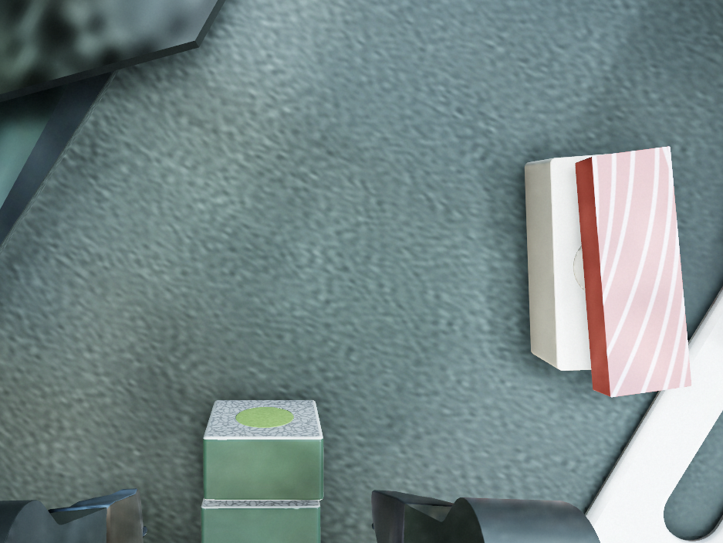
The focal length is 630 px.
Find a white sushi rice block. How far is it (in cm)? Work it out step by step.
Location: (545, 181)
Edge pixels: (552, 365), (564, 157)
Apparent size = √((564 - 552)² + (365 - 157)²) = 208 px
True size ≈ 6.8 cm
Distance from the camera = focal length · true size / apparent size = 630 · 6.8 / 208 = 20.6 cm
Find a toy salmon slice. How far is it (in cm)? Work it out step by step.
Location: (628, 263)
Edge pixels: (621, 152), (642, 393)
Apparent size = √((642 - 621)² + (393 - 152)²) = 242 px
True size ≈ 7.4 cm
Distance from the camera = focal length · true size / apparent size = 630 · 7.4 / 242 = 19.3 cm
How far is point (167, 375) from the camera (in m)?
0.229
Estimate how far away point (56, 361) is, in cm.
22.9
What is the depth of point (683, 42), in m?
0.221
